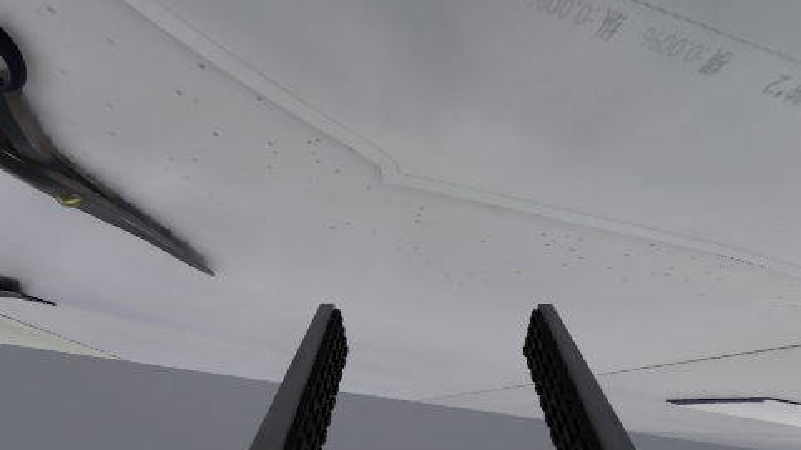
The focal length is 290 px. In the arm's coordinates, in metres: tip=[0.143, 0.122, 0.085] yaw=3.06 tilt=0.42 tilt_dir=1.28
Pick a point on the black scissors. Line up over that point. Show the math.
Black scissors: pixel (37, 165)
Spot straight below the gripper: (445, 156)
Error right in the picture: about -0.251 m
Error up in the picture: about -0.020 m
Picture right, in the arm's axes = (cos(yaw), sin(yaw)) = (cos(3.06), sin(3.06)) = (-0.997, 0.082)
Picture up, in the arm's axes = (-sin(yaw), cos(yaw)) = (-0.082, -0.997)
Move = error right * picture right + error up * picture up = -0.251 * (-0.997, 0.082) + (-0.020) * (-0.082, -0.997) = (0.252, -0.001) m
Goal = tip + move = (0.143, 0.122) + (0.252, -0.001) = (0.395, 0.121) m
Length of the move = sqrt(0.252^2 + (-0.001)^2) = 0.252 m
Lined up before the move (within 0.02 m)? 0.252 >= 0.02, so no
